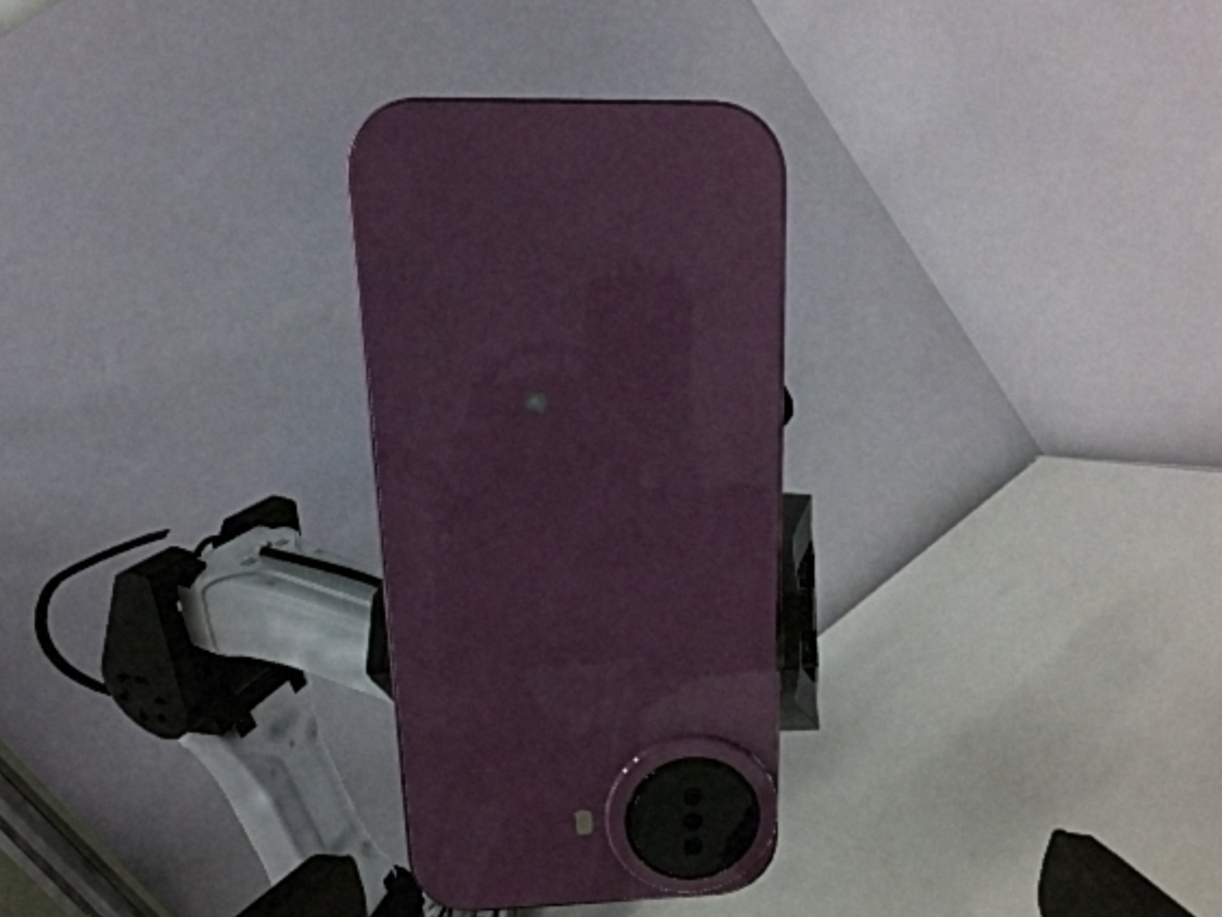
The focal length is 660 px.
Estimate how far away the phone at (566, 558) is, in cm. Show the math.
True span ≈ 14.5 cm
Opposite edges: (566, 98), (566, 905)
Span in the image = 905 - 98 = 807 px
Depth = focal length * true span / span in the image = 660 * 14.5 / 807 = 11.9 cm
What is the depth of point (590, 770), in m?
0.12
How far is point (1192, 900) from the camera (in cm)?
31.5
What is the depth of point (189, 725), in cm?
37.7
